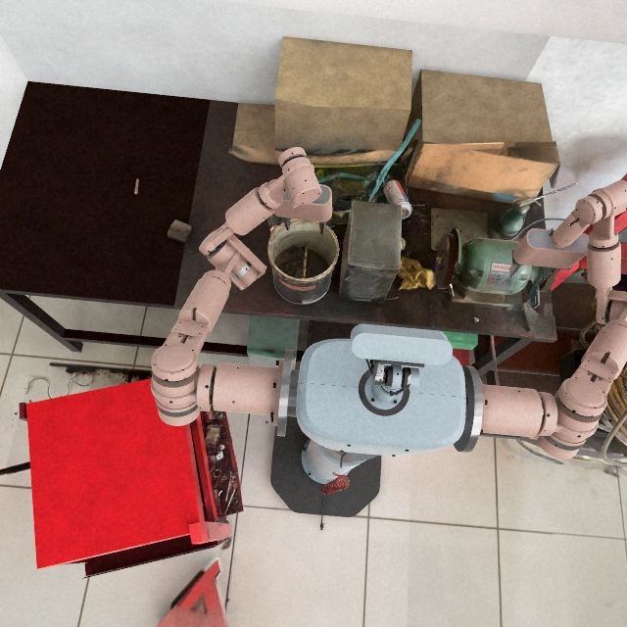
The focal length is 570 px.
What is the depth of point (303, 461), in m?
2.28
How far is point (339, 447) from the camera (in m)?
1.07
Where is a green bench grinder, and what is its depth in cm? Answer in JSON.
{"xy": [485, 273], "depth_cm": 155.0}
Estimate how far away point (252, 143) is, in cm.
185.6
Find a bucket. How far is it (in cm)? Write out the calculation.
Pixel: (303, 229)
Edge pixels: (269, 261), (336, 261)
Size in the image = 336 - 269 = 67 px
Actual size ≈ 18.1 cm
Distance = focal length · actual size / size in the image = 570 · 18.1 / 67 = 154.0 cm
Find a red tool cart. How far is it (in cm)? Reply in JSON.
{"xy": [81, 483], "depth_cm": 144.4}
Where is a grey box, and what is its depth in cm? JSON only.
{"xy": [366, 231], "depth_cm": 151.4}
